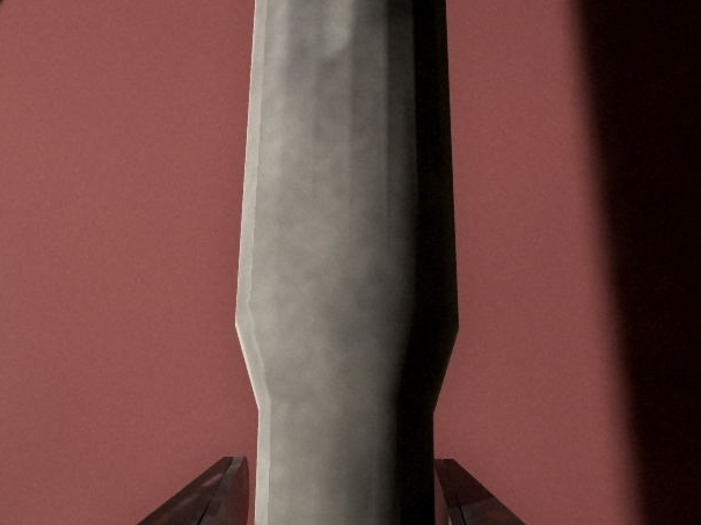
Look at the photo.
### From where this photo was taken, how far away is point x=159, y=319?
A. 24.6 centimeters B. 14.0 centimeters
B.

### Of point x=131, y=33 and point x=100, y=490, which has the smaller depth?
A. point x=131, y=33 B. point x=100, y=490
B.

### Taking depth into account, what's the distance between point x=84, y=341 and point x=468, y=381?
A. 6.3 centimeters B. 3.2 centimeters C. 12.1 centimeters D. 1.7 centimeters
A.

